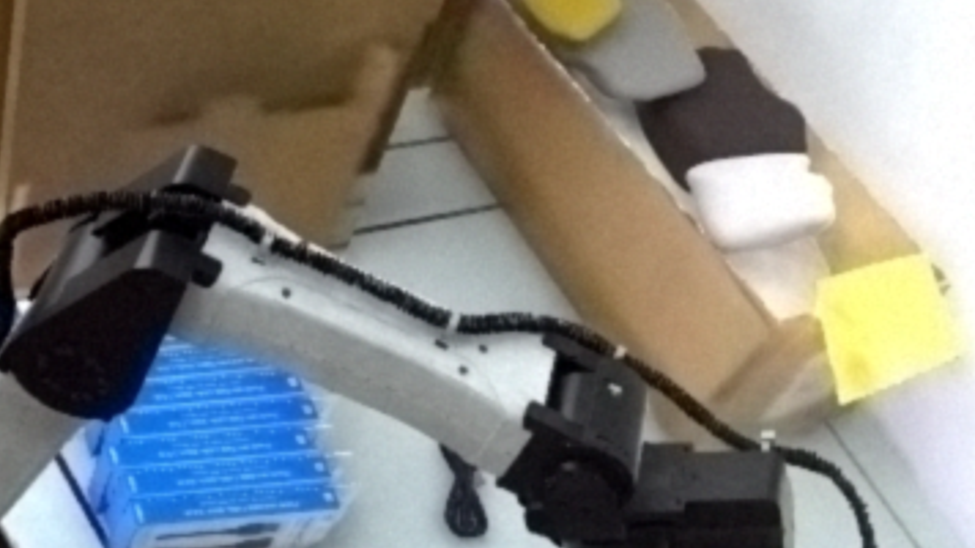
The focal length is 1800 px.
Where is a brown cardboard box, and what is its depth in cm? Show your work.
Position in the image: (653, 116)
Endpoints: (566, 299), (791, 103)
Size in the image = √((791 − 566)² + (299 − 103)²) = 298 px
Real size ≈ 26.3 cm
Depth = focal length × real size ÷ size in the image = 1800 × 26.3 ÷ 298 = 158.9 cm
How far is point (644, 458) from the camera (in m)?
0.97
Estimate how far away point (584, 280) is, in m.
1.60
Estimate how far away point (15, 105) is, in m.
1.20
